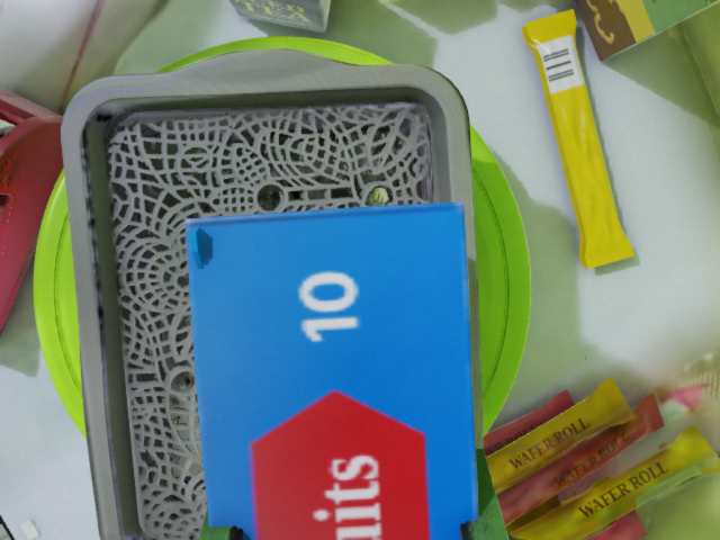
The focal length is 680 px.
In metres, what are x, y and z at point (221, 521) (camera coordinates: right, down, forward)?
(-0.026, 0.047, 0.128)

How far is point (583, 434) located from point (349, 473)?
0.383 m

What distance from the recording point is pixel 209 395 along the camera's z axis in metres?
0.126

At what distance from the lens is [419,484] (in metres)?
0.127

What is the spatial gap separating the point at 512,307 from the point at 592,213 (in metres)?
0.097

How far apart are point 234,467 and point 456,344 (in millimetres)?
47

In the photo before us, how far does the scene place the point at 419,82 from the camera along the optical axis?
30.6cm

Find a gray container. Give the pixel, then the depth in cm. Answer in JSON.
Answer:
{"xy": [452, 177], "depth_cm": 31.1}

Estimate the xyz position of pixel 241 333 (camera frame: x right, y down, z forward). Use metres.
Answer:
(-0.022, 0.012, 0.125)

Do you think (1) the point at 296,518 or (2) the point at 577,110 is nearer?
(1) the point at 296,518

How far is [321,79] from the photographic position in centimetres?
30.5

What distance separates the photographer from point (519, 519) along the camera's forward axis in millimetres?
492

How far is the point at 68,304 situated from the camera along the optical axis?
42.5 cm

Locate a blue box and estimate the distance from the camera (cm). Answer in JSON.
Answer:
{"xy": [383, 293], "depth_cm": 12.4}

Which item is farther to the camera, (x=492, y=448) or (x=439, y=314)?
(x=492, y=448)

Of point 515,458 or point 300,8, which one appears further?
point 515,458

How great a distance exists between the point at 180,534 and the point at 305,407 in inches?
10.09

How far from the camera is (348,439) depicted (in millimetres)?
126

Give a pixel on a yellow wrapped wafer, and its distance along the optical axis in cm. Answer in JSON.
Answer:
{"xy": [651, 469], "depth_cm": 46.8}

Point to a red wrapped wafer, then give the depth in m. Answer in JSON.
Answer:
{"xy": [591, 450], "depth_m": 0.476}

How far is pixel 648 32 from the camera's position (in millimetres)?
393
